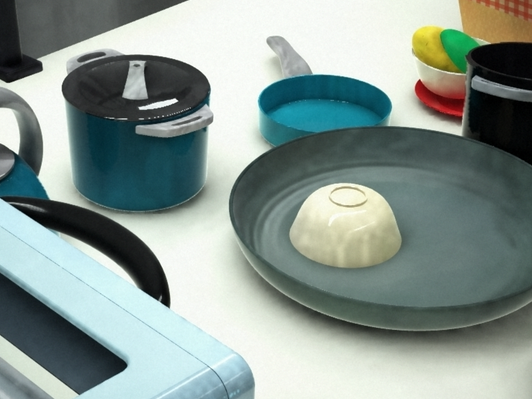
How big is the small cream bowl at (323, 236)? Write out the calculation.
True size ~ 7.6 cm
Edges: (292, 225), (396, 225)
Size in the image = 396 - 292 = 104 px
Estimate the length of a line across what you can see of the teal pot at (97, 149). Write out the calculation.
True size ~ 10.6 cm
Edges: (70, 159), (208, 144)
Size in the image = sqrt((208 - 70)**2 + (159 - 144)**2) = 139 px
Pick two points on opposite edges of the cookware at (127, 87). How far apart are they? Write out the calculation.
True size ~ 11.2 cm
Edges: (61, 87), (209, 87)
Size in the image = 209 - 61 = 148 px
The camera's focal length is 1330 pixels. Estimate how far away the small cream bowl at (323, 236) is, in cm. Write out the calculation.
Depth = focal length * true size / size in the image = 1330 * 7.6 / 104 = 97.2 cm
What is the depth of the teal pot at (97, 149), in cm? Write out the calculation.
Depth = focal length * true size / size in the image = 1330 * 10.6 / 139 = 101.4 cm
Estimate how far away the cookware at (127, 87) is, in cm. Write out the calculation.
Depth = focal length * true size / size in the image = 1330 * 11.2 / 148 = 100.6 cm
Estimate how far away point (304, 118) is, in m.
1.146
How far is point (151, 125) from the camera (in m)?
0.966
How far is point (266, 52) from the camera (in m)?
1.270
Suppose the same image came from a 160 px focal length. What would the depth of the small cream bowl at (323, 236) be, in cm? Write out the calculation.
Depth = focal length * true size / size in the image = 160 * 7.6 / 104 = 11.7 cm
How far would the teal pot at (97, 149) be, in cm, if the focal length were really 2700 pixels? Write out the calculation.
Depth = focal length * true size / size in the image = 2700 * 10.6 / 139 = 205.9 cm
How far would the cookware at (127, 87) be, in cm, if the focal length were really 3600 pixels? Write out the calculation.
Depth = focal length * true size / size in the image = 3600 * 11.2 / 148 = 272.4 cm
